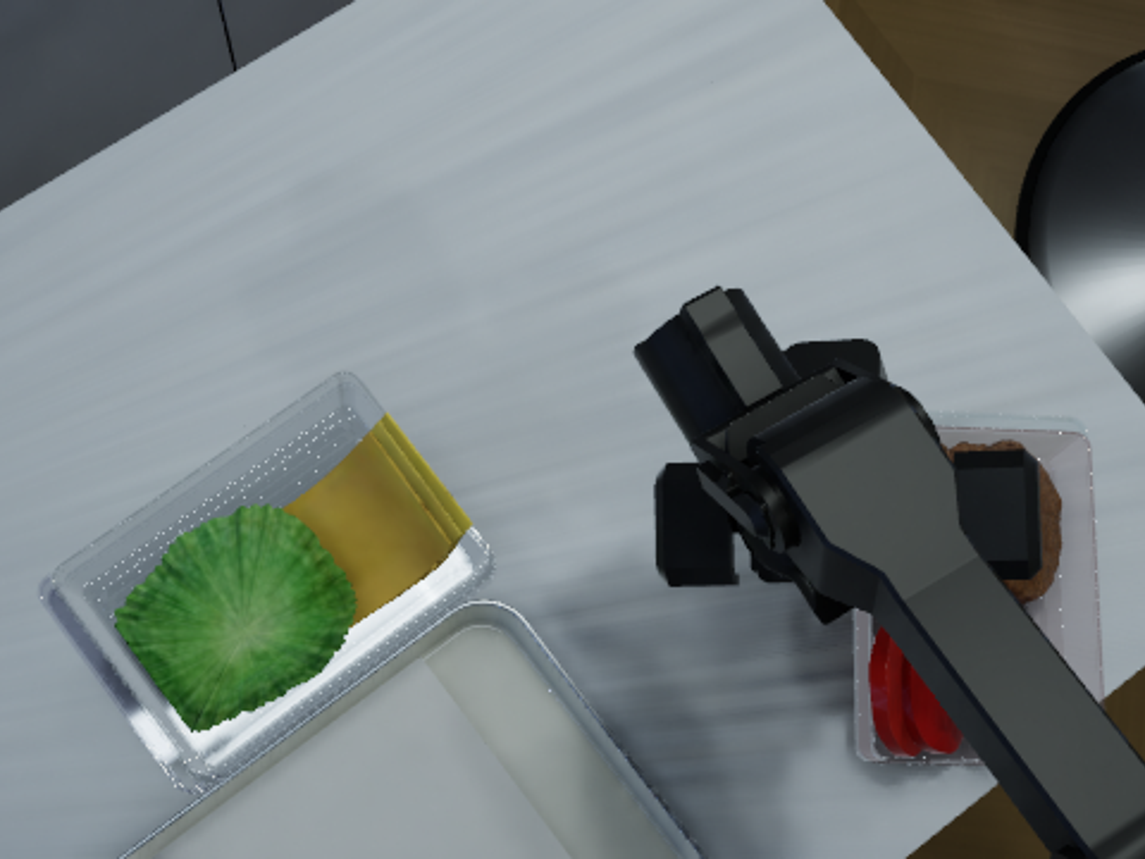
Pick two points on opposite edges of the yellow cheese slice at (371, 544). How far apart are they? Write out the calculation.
Physical span ≈ 7.6 cm
Endpoints: (323, 477), (404, 591)
Span in the image = √((404 - 323)² + (591 - 477)²) = 140 px
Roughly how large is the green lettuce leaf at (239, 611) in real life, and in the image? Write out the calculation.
Physical span ≈ 11.1 cm
Endpoints: (150, 675), (326, 550)
Span in the image = √((326 - 150)² + (675 - 550)²) = 216 px
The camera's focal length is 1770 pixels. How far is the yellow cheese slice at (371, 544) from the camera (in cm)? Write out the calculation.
Distance from the camera = focal length · physical span / span in the image = 1770 · 7.6 / 140 = 96.1 cm
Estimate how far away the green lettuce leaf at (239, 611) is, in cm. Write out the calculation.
Distance from the camera = focal length · physical span / span in the image = 1770 · 11.1 / 216 = 91.0 cm
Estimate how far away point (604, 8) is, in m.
1.102
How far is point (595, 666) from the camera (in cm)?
99.8
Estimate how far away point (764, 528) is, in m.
0.691
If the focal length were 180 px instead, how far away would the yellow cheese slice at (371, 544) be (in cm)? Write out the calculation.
Distance from the camera = focal length · physical span / span in the image = 180 · 7.6 / 140 = 9.8 cm
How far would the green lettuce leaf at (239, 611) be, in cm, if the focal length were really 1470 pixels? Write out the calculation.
Distance from the camera = focal length · physical span / span in the image = 1470 · 11.1 / 216 = 75.5 cm
